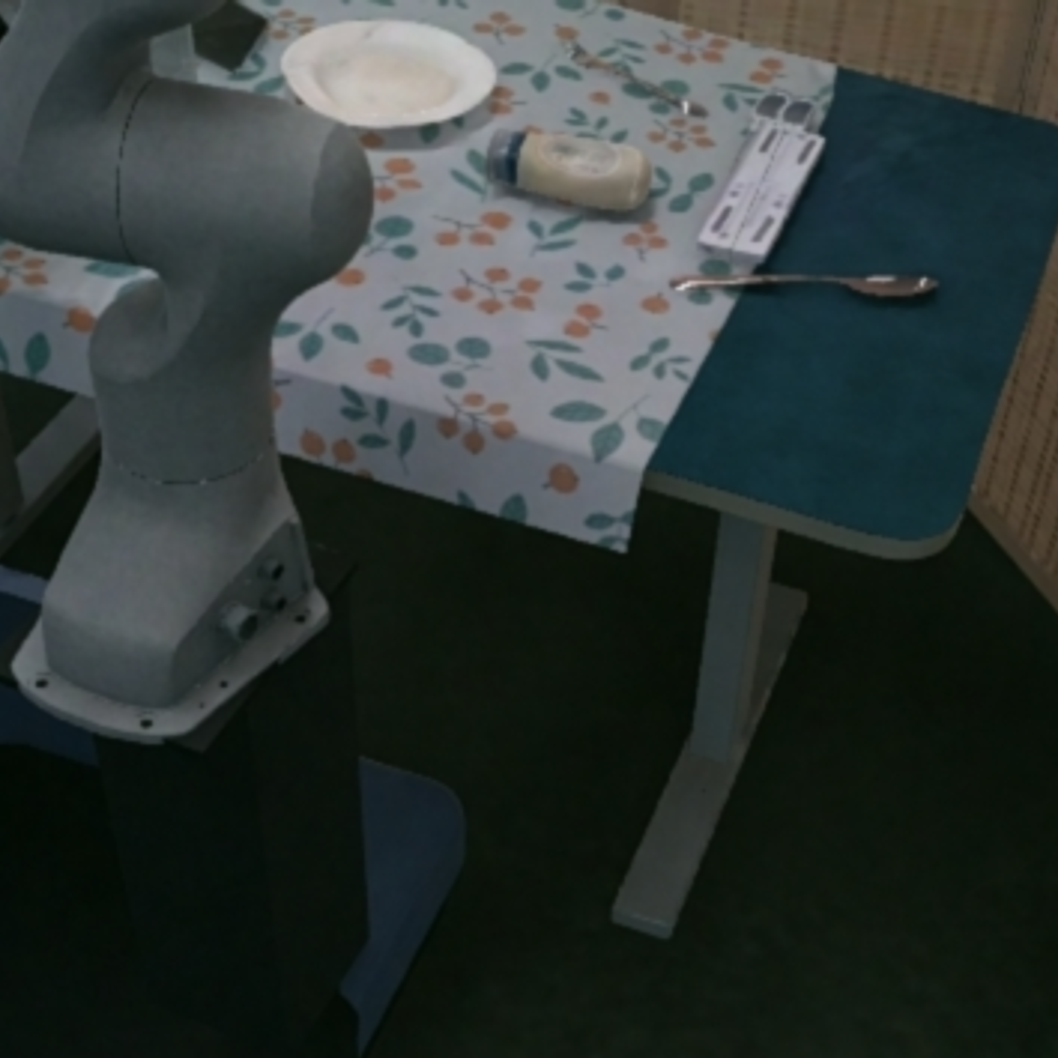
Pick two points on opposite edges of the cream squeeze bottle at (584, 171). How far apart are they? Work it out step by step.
True size ≈ 12.2 cm
Edges: (517, 160), (651, 182)
Size in the image = √((651 − 517)² + (182 − 160)²) = 136 px
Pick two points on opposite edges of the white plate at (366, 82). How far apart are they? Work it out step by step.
True size ≈ 20.3 cm
Edges: (283, 74), (496, 74)
Size in the image = 496 − 283 = 213 px
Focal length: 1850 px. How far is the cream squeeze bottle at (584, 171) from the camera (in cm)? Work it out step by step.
Distance from the camera = focal length × true size ÷ size in the image = 1850 × 12.2 ÷ 136 = 166.0 cm
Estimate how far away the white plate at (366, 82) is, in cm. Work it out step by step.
Distance from the camera = focal length × true size ÷ size in the image = 1850 × 20.3 ÷ 213 = 176.3 cm
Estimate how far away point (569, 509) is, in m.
1.473
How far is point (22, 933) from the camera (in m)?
1.826
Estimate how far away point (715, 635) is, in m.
1.994
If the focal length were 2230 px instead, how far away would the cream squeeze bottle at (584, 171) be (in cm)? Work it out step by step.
Distance from the camera = focal length × true size ÷ size in the image = 2230 × 12.2 ÷ 136 = 200.0 cm
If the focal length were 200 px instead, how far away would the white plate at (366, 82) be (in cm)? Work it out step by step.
Distance from the camera = focal length × true size ÷ size in the image = 200 × 20.3 ÷ 213 = 19.1 cm
